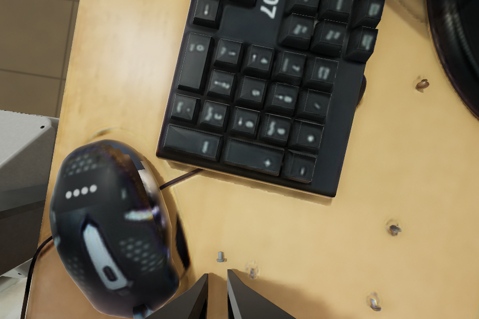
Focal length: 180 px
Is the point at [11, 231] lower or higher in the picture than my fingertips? Higher
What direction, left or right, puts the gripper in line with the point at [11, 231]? left
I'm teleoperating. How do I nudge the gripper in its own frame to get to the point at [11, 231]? 36.8 centimetres to the left / 4.8 centimetres down / 18.8 centimetres forward
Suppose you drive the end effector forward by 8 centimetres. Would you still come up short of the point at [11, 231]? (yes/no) Yes
